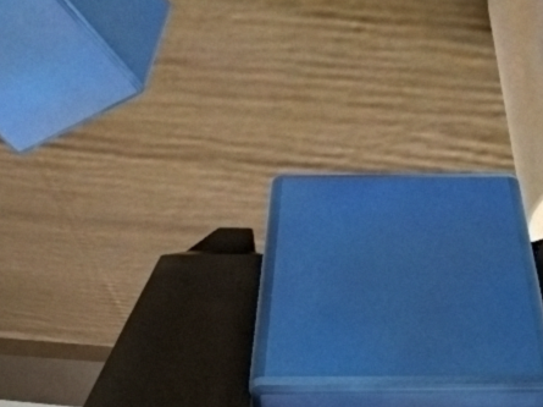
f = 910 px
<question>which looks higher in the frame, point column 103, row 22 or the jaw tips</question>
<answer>Point column 103, row 22.</answer>
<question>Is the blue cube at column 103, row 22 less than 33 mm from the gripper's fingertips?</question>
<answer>No.</answer>
